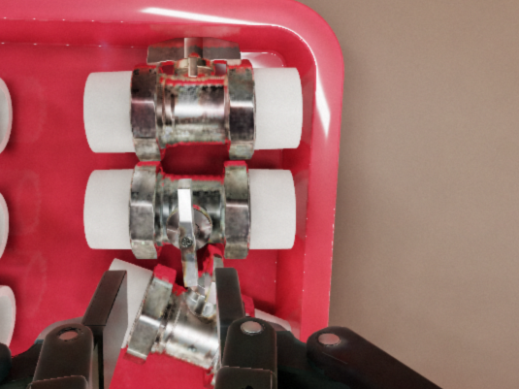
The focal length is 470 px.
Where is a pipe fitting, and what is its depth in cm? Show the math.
Pixel: (228, 218)
Edges: (84, 224), (295, 224)
Size in the image = 295 − 84 = 211 px
Actual size ≈ 10.1 cm
Distance from the camera = focal length × actual size ÷ size in the image = 470 × 10.1 ÷ 211 = 22.5 cm
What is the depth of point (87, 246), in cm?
26.9
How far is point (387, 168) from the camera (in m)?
0.268
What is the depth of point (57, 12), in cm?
22.3
